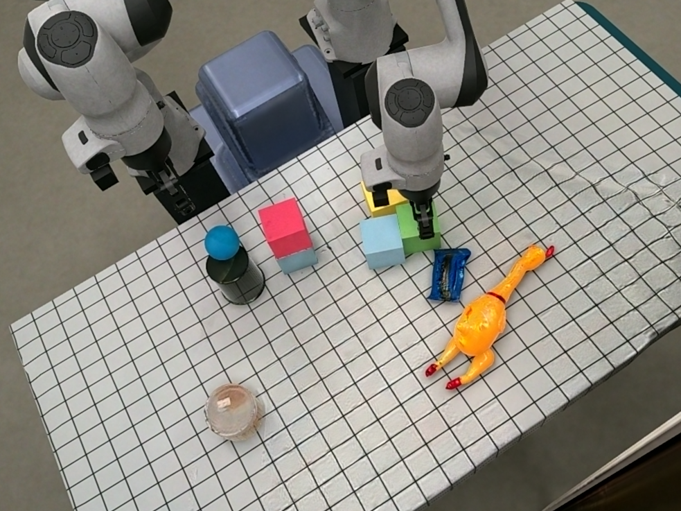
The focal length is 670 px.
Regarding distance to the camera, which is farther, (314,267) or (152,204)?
(152,204)

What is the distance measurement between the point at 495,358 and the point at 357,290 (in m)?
0.280

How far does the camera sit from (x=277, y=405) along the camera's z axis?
118.5cm

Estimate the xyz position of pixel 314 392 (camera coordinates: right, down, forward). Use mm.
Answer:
(-47, 244, 1184)

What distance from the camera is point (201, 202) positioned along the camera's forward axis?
1527 mm

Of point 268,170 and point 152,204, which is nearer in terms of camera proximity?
point 268,170

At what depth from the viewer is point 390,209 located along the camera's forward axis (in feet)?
4.103

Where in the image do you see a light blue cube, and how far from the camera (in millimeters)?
[375,245], 1208 millimeters

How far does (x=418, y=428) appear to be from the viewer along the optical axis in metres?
1.130

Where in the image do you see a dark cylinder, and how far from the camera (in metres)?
[235, 286], 1.208 metres

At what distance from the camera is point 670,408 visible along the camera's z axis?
176.2cm

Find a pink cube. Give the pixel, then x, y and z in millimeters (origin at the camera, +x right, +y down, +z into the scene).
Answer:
(286, 236), at (-95, -34, 1167)

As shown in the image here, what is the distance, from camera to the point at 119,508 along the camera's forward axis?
1.153 metres

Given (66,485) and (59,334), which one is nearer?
(66,485)

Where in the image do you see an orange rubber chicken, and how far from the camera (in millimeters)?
[471,331], 1112 millimeters

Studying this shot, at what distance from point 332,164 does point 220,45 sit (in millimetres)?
1420

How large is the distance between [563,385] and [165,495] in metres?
0.707

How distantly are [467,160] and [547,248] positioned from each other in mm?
243

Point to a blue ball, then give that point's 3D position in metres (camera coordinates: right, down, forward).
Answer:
(222,241), at (-0.207, -0.024, 1.162)

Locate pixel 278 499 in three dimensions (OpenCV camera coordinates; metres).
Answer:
(-0.105, 0.409, 1.116)

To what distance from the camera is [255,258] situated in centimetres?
131.7

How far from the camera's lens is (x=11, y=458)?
1.996 metres
